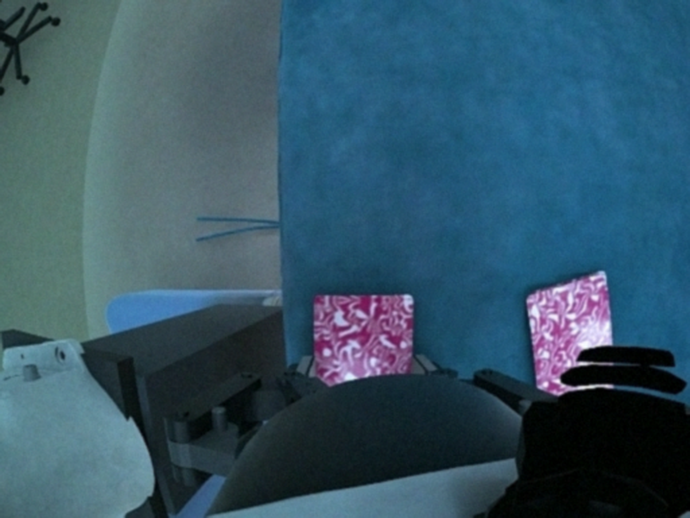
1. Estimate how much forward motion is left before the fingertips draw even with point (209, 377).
0.139 m
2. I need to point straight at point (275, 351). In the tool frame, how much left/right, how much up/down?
0.121 m to the left / 0.069 m down
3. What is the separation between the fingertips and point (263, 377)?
0.333 m
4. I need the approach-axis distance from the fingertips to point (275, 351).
0.349 m
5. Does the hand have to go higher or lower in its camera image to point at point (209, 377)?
Down
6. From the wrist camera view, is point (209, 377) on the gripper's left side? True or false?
True
